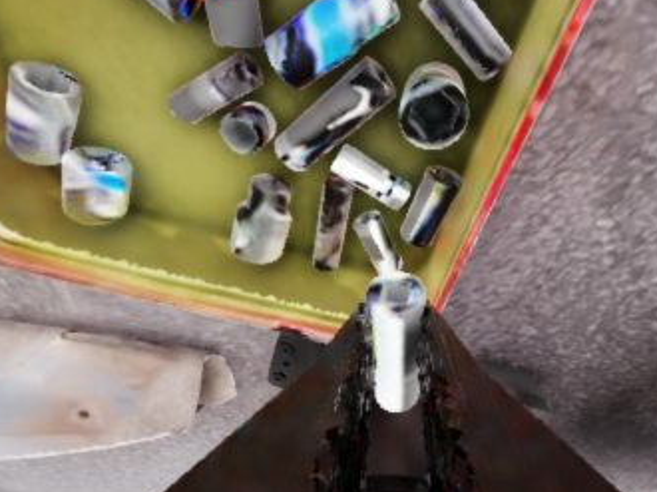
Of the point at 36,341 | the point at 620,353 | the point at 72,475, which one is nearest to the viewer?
the point at 620,353

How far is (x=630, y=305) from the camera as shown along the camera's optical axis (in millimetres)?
184

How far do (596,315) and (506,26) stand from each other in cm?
18.3

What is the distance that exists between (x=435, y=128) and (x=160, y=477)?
64.9cm

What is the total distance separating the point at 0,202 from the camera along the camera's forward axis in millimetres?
205

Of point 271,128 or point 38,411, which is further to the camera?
point 38,411

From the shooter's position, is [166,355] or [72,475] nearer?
[166,355]

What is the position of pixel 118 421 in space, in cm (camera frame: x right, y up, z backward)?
(-15.7, -13.6, -32.3)

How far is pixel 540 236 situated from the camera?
171 millimetres

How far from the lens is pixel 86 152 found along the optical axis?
7.75 inches

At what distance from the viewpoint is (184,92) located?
6.24 inches

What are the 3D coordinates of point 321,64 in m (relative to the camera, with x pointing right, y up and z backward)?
(-0.001, 0.068, -0.128)

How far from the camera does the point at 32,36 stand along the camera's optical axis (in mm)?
176

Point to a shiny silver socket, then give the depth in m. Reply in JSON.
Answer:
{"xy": [389, 291], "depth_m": 0.095}

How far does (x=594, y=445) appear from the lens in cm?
29.1

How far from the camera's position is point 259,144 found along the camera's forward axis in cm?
15.9

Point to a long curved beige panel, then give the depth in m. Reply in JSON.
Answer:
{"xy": [104, 395], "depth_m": 0.320}

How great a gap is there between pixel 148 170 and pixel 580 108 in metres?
0.215

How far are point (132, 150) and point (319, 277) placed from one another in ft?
0.381
